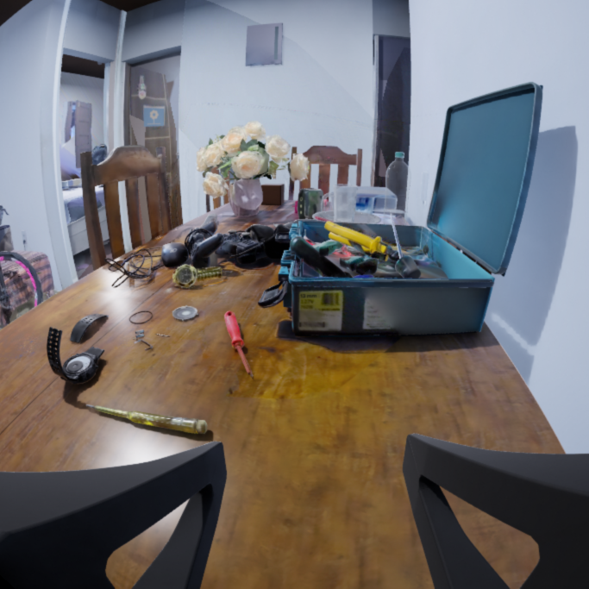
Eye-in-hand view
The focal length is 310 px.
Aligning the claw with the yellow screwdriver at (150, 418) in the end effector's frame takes 0.154 m to the left and 0.091 m down.
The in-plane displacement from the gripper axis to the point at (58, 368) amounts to 0.284 m to the left and 0.061 m down.
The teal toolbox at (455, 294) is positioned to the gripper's right.
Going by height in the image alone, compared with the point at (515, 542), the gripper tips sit higher.
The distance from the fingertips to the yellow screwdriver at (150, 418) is 0.242 m.
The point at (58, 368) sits 0.337 m from the gripper's fingertips.
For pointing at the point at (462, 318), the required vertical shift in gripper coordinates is down.
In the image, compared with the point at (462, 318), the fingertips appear lower.
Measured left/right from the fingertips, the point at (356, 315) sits 0.062 m to the right.
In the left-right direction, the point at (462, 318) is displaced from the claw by 0.220 m to the right.
